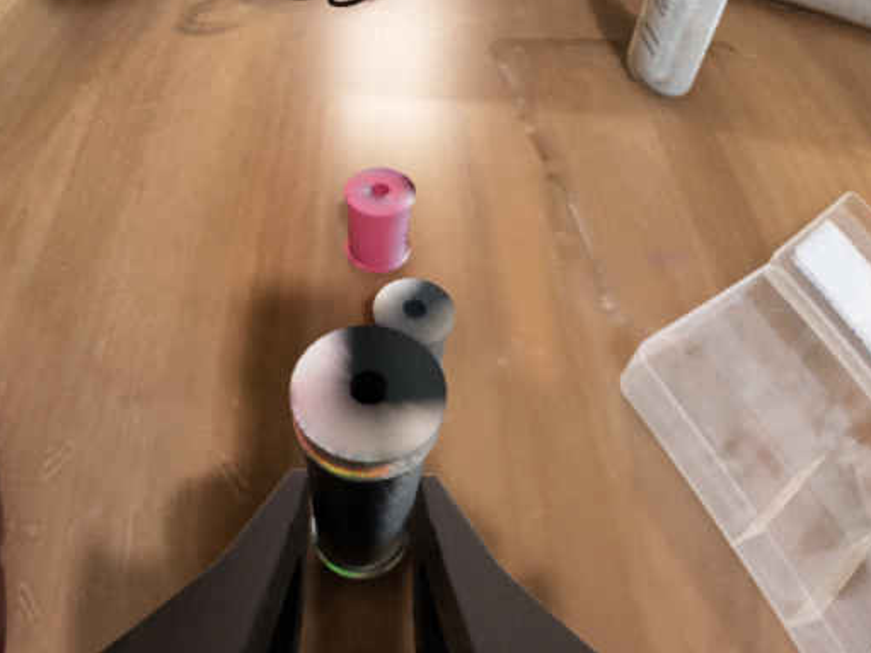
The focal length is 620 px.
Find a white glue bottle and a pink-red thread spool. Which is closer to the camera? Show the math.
White glue bottle: pixel (674, 12), depth ≈ 18.6 cm
Pink-red thread spool: pixel (372, 246), depth ≈ 16.0 cm
Depths: 16.0 < 18.6
Closer to the camera: pink-red thread spool
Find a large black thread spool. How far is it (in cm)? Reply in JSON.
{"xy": [379, 420], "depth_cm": 7.6}
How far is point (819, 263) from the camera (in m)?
0.165
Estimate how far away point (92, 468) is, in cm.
13.8
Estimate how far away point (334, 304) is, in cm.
16.4
